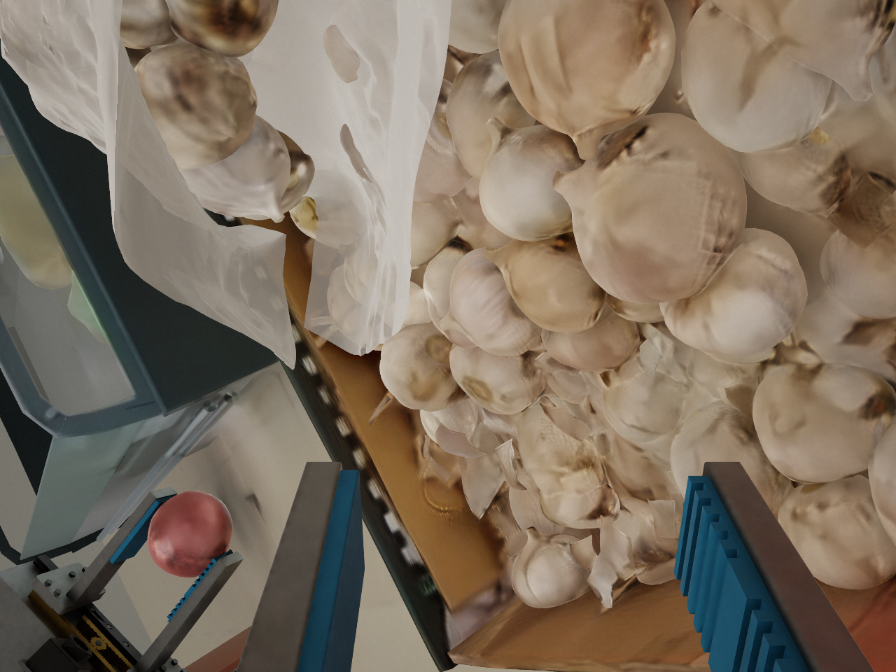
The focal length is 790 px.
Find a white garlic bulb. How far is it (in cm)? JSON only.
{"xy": [550, 574], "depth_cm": 45.9}
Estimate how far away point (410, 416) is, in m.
0.541
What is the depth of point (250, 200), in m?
0.381
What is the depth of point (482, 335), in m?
0.385
